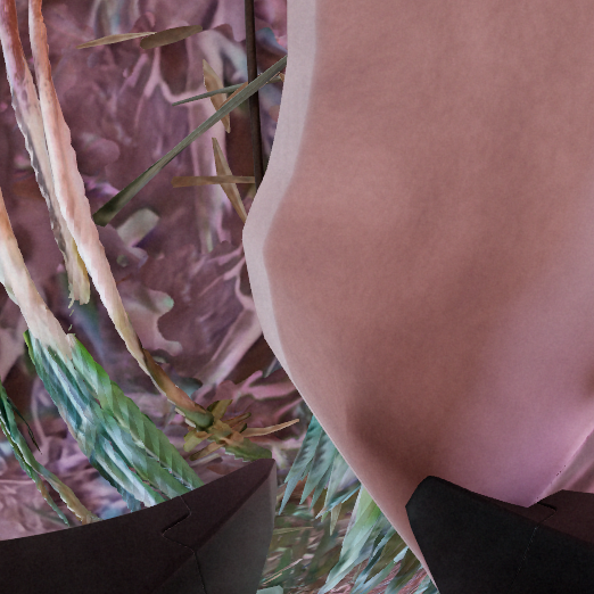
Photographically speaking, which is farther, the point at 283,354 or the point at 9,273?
the point at 9,273

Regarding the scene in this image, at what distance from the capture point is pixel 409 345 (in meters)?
0.069

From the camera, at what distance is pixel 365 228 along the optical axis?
9.1cm

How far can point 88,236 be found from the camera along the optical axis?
228 millimetres

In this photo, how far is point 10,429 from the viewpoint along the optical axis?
0.245 meters

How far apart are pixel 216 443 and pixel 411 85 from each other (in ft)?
1.165

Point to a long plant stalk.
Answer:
(26, 99)

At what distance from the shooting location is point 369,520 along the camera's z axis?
8.17 inches

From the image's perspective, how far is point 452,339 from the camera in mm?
60

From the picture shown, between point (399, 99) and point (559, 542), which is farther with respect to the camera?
point (399, 99)

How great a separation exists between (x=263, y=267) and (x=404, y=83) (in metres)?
0.091

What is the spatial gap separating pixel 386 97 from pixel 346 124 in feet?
0.066

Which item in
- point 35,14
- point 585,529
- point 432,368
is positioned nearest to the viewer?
point 585,529

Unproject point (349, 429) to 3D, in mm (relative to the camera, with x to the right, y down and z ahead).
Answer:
(15, 39, 103)

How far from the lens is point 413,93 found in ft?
0.247

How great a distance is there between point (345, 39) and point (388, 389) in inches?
4.12

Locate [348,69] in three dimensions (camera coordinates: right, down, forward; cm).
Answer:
(1.6, -7.0, 9.8)

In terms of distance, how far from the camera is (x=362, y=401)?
8.9 centimetres
